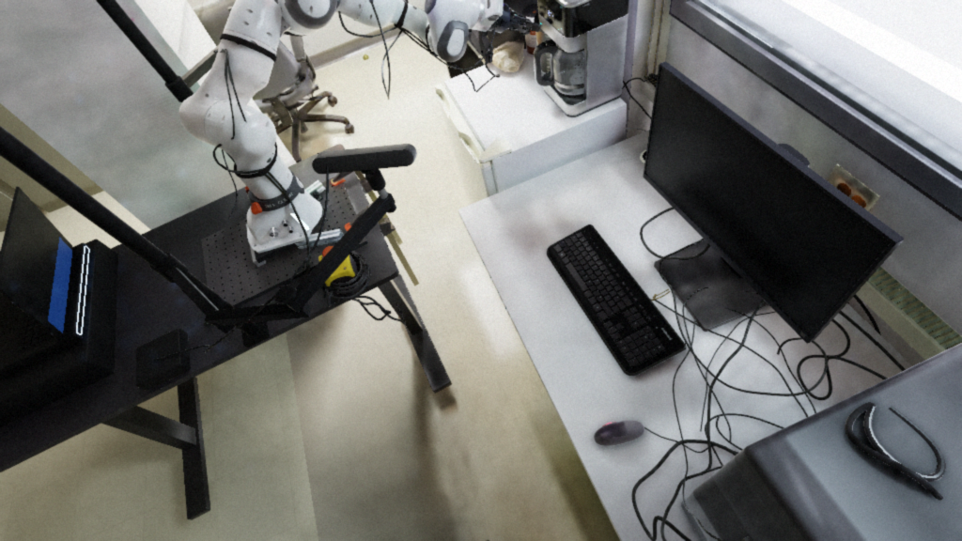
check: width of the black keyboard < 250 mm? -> yes
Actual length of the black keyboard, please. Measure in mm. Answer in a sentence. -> It measures roughly 447 mm.
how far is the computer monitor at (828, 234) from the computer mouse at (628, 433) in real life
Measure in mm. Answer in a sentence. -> I'd say 561 mm.
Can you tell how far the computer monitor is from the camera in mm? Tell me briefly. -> Looks like 792 mm.
